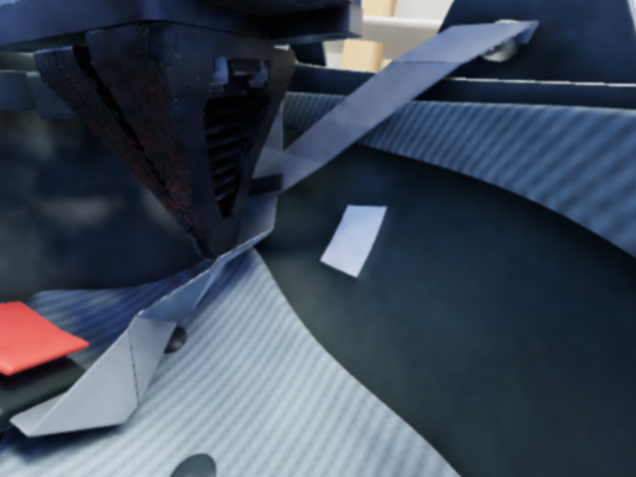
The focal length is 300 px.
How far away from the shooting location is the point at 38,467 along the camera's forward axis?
0.072 meters

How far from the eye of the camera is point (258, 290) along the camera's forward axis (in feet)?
0.411

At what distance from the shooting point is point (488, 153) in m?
0.070

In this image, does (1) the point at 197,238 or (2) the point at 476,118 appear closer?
(2) the point at 476,118

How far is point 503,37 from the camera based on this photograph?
0.277ft

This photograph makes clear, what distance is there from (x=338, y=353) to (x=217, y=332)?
0.047m

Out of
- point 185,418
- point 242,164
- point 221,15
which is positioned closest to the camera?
point 221,15

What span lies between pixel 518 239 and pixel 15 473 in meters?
0.123

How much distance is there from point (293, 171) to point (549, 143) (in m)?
0.084

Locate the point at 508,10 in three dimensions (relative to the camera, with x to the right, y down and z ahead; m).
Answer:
(0.058, -0.071, 0.090)

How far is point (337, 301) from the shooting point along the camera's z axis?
0.369 ft

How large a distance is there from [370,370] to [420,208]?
5.1cm

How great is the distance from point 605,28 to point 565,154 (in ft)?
0.155

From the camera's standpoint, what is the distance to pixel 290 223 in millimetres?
143

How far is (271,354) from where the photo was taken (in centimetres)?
10.3

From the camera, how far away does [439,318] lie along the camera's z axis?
0.272ft

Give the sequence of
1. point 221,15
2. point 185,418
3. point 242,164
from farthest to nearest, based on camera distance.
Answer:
point 242,164 → point 185,418 → point 221,15

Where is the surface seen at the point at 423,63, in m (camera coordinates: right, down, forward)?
(0.033, -0.057, 0.094)

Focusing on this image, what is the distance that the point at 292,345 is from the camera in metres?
0.103

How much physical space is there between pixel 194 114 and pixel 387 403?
0.085 m

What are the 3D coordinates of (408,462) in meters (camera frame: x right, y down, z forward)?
(0.015, 0.039, 0.061)

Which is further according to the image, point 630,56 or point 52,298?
point 52,298

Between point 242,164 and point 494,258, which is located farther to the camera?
point 242,164
